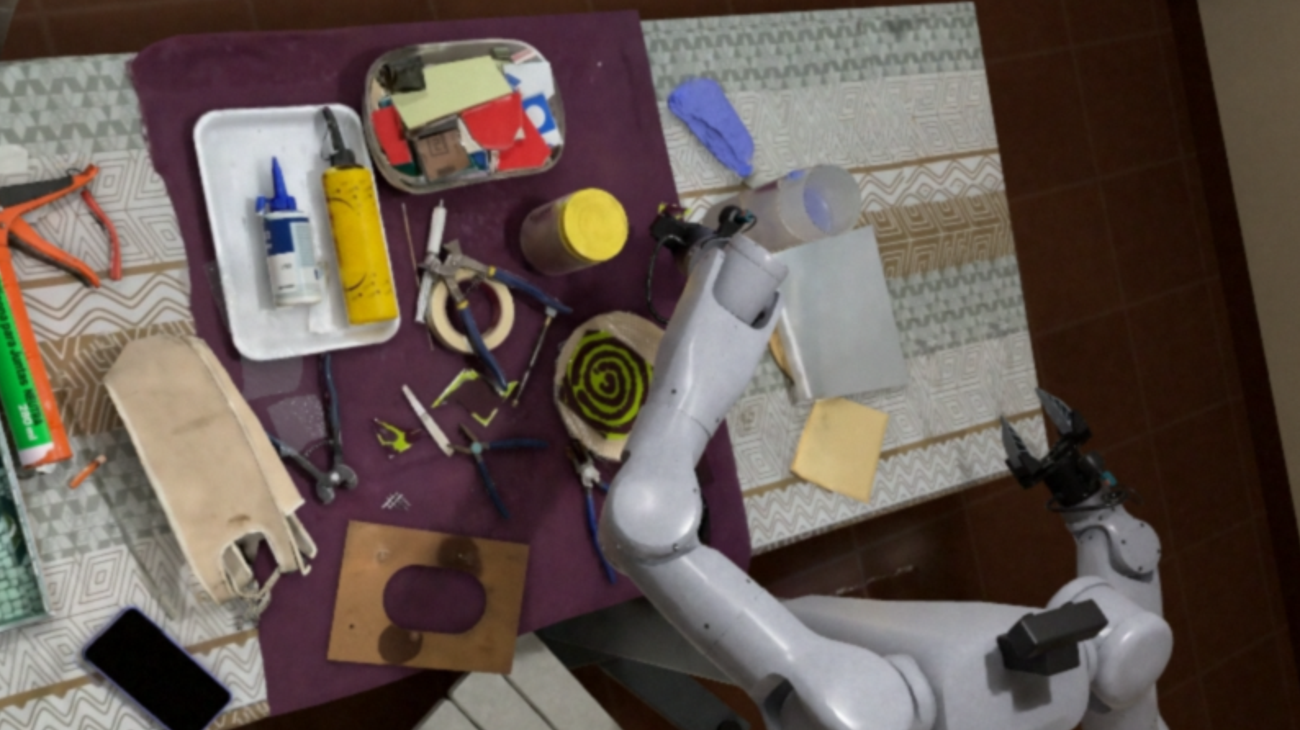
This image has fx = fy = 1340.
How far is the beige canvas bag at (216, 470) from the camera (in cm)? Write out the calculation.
True size ≈ 13.7 cm
Endpoints: (158, 503), (270, 441)
Apparent size = sqrt((270 - 158)^2 + (503 - 441)^2) = 128 px
Distance from the camera = focal length * true size / apparent size = 1340 * 13.7 / 128 = 143.4 cm
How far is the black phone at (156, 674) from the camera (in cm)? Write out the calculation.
True size ≈ 16.2 cm
Endpoints: (103, 626), (211, 723)
Apparent size = sqrt((211 - 103)^2 + (723 - 626)^2) = 145 px
Distance from the camera = focal length * true size / apparent size = 1340 * 16.2 / 145 = 149.7 cm
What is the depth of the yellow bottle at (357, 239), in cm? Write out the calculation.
True size ≈ 18.6 cm
Endpoints: (343, 165), (374, 323)
Apparent size = sqrt((374 - 343)^2 + (323 - 165)^2) = 161 px
Distance from the camera = focal length * true size / apparent size = 1340 * 18.6 / 161 = 154.8 cm
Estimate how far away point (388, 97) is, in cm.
160.3
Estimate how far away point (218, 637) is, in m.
1.533
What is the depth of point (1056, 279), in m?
3.281
